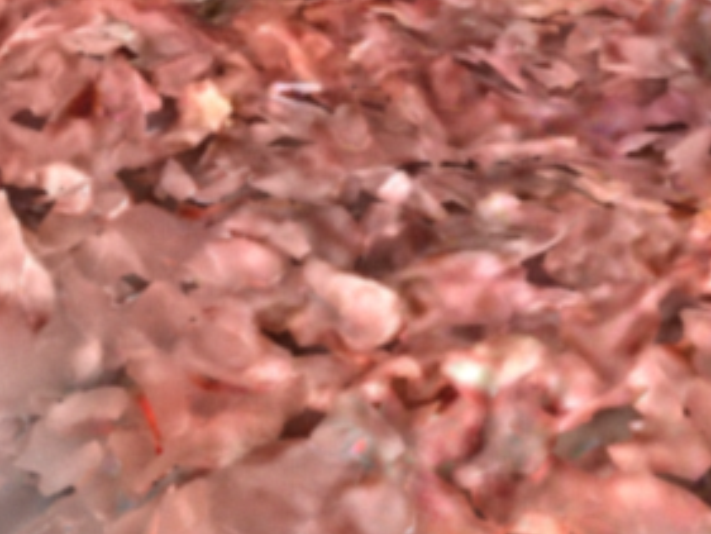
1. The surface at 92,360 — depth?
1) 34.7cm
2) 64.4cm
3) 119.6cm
1) 34.7cm
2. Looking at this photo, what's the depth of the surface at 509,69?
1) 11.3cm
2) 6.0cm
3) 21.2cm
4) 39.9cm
4) 39.9cm
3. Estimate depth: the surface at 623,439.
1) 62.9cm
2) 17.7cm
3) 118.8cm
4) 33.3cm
4) 33.3cm
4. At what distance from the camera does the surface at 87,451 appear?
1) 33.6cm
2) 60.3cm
1) 33.6cm
